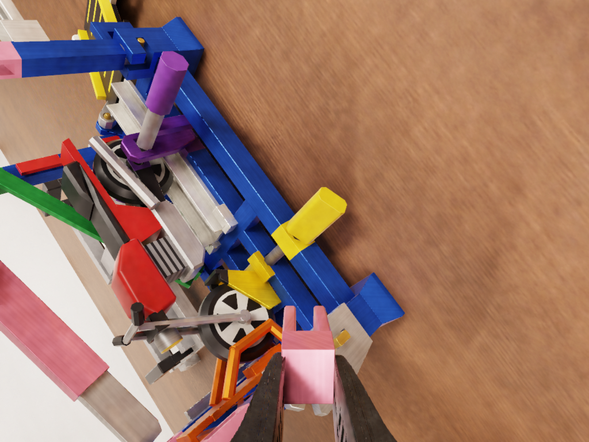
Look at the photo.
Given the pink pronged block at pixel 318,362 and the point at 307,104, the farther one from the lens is the point at 307,104.
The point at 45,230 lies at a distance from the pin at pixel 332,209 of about 59 centimeters.
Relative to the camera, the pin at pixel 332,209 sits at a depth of 20 centimeters.
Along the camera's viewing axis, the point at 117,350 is 60 centimeters out.
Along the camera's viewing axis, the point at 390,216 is 21 centimeters out.
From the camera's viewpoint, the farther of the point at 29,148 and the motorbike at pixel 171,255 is the point at 29,148.
